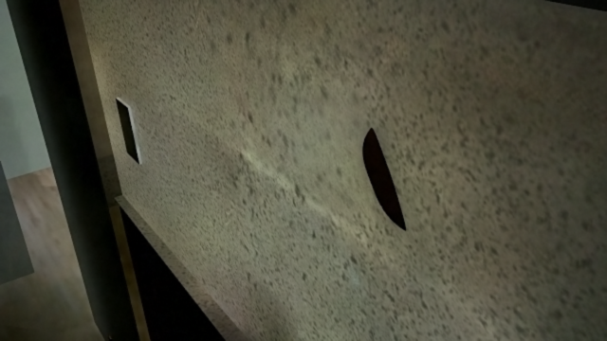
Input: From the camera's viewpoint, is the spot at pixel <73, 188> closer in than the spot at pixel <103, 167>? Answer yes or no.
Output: No.
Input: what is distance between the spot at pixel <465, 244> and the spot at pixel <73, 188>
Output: 161.4 centimeters.
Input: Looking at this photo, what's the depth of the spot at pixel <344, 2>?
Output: 54.1 centimeters.
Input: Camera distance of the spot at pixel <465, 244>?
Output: 50.2 centimeters.
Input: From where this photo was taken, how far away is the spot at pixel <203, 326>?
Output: 118.4 centimeters.
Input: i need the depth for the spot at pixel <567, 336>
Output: 43.9 centimeters.
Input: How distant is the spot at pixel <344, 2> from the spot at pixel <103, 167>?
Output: 101.4 centimeters.
